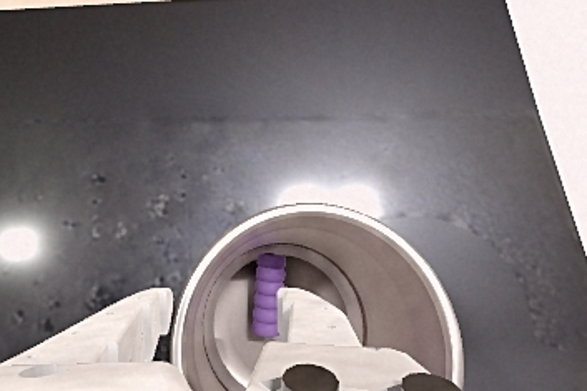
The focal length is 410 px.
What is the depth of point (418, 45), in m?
0.265
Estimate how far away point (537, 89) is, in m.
0.259
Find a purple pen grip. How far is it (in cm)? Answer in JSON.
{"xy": [266, 300], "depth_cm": 19.2}
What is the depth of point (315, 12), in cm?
27.0
